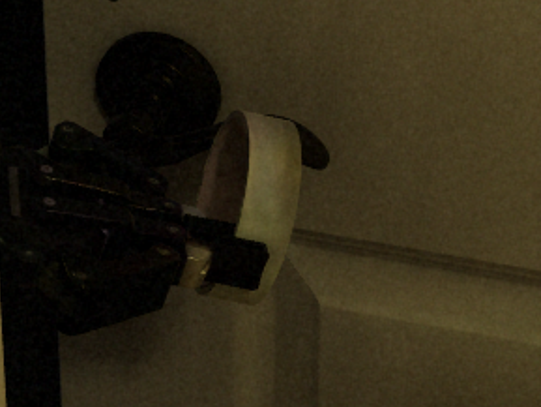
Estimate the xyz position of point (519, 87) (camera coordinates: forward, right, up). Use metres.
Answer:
(1.312, 0.120, 0.056)

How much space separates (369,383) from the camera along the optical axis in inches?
56.73

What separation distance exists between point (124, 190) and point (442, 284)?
0.869 feet

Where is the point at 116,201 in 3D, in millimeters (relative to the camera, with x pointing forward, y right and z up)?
(1189, -67, 1)

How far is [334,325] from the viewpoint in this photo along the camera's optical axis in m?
1.426

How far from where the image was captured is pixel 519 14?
1289 millimetres

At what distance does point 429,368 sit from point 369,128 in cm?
14.7

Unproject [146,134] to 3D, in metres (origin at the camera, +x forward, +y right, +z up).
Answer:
(1.325, -0.060, 0.034)

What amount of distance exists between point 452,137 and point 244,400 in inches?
8.67

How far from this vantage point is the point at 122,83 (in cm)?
136.7

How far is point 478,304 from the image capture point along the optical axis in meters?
1.400

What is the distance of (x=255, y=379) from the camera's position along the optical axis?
1.470 metres

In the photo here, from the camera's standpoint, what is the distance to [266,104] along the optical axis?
135.9 cm

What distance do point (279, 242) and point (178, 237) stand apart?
0.050 meters

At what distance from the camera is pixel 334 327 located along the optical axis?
4.681 feet

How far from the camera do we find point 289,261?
1.422 metres

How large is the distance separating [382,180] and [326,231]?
0.153ft
